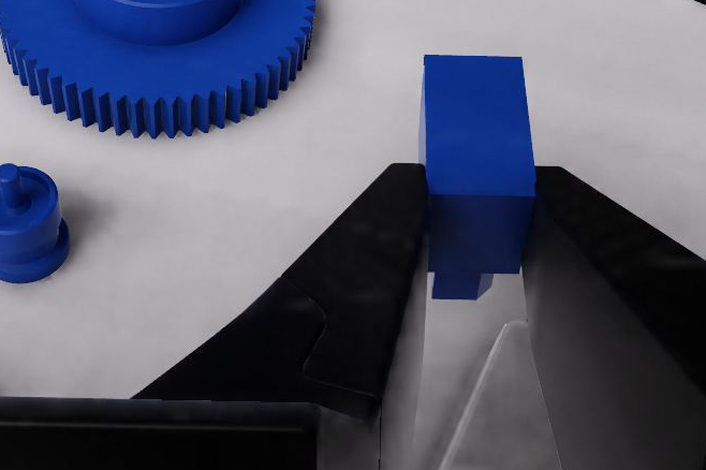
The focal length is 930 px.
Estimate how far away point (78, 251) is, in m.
0.16
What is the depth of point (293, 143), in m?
0.18
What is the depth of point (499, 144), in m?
0.10
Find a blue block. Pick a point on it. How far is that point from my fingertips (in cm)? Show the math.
Where the fingertips would meet: at (462, 206), depth: about 11.0 cm
Blue block: at (486, 109), depth: about 10.8 cm
Ahead = object depth - fingertip depth = 10.8 - 11.0 = -0.2 cm
Right of the fingertips: about 0.3 cm
Down from the fingertips: about -1.2 cm
Straight-line distance = sqrt(ahead^2 + right^2 + down^2) = sqrt((-0.2)^2 + 0.3^2 + (-1.2)^2) = 1.3 cm
